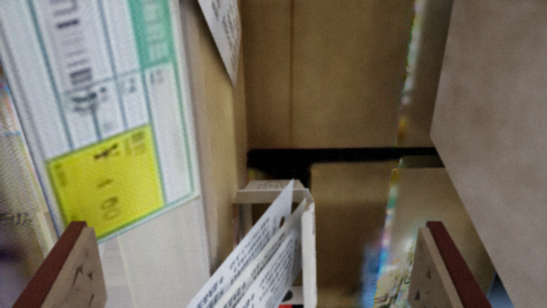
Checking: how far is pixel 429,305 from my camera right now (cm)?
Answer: ~11.3 cm
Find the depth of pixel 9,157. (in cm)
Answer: ~24.3 cm
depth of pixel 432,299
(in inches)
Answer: ~4.4 in
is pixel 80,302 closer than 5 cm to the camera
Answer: no
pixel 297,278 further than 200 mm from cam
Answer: yes
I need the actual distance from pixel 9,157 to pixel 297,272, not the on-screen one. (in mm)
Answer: ~145 mm
